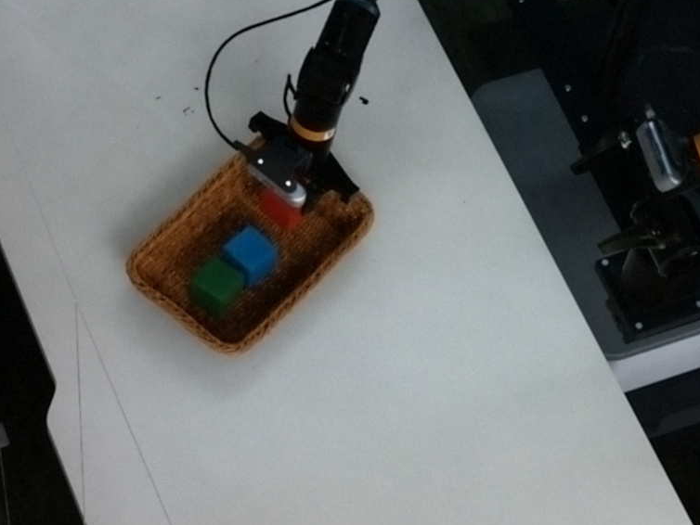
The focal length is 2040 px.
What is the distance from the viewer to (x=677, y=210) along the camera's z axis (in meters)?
2.470

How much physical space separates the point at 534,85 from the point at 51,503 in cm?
101.1

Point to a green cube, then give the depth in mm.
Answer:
[209,281], 2553 mm

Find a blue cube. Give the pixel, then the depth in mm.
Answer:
[247,261], 2574 mm

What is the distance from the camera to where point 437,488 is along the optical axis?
251.6 cm

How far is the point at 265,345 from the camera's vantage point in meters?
2.591

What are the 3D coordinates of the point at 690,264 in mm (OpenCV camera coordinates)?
(414, 3, 2469)

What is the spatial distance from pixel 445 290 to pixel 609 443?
0.966 ft

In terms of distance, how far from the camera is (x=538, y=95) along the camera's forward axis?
3163 mm

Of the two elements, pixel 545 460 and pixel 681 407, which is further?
pixel 681 407

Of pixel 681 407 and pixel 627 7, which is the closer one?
pixel 627 7

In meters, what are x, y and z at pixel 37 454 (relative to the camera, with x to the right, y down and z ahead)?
(-0.503, 0.309, 3.297)

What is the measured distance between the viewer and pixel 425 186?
2732 millimetres

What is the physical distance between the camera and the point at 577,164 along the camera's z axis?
94.74 inches

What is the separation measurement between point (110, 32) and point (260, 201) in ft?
1.105

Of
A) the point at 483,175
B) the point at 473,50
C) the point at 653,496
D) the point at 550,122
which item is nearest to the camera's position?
the point at 653,496

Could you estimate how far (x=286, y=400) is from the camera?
2.555 metres

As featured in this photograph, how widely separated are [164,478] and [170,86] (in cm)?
57.5

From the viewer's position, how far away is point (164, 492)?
8.130ft
